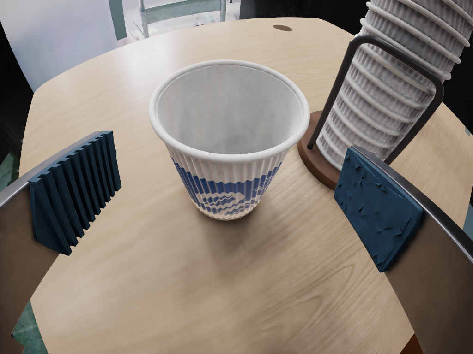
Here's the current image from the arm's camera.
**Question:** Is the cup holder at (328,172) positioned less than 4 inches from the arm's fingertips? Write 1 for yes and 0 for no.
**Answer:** 0

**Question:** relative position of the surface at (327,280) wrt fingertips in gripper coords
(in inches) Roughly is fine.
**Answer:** 3 right / 4 down / 1 forward

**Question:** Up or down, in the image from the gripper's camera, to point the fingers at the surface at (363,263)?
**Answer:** down

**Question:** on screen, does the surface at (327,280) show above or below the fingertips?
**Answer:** below

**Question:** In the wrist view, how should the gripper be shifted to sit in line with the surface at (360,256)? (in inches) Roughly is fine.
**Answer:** 4 right / 4 down

